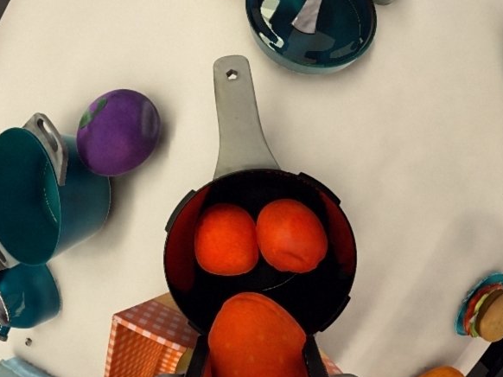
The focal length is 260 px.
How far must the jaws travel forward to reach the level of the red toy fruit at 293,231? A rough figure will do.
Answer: 7 centimeters
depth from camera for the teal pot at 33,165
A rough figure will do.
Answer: 21 centimeters
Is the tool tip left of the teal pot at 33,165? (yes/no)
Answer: No
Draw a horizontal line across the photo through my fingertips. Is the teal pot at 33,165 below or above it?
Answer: Above
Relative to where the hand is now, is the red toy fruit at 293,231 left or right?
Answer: Right
